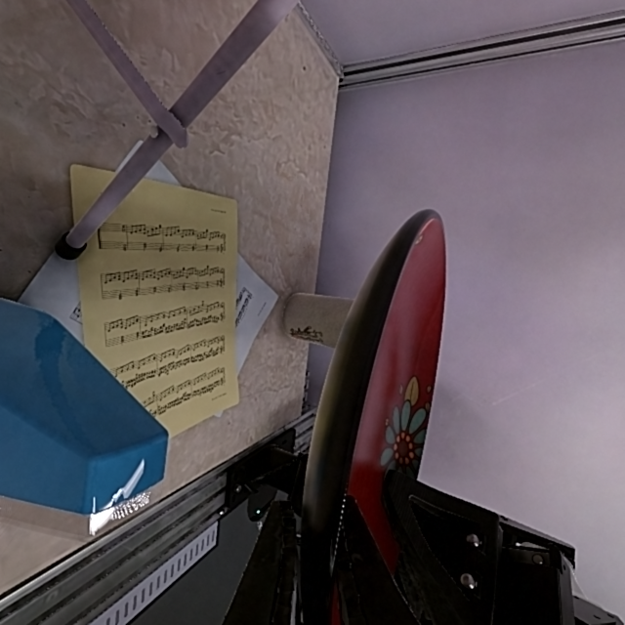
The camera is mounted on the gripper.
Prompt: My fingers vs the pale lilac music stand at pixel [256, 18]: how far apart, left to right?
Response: left by 21 mm

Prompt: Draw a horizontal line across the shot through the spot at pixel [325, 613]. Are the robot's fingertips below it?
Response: no

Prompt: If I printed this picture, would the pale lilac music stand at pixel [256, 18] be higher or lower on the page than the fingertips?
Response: higher

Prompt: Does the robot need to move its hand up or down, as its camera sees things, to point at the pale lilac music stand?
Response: up

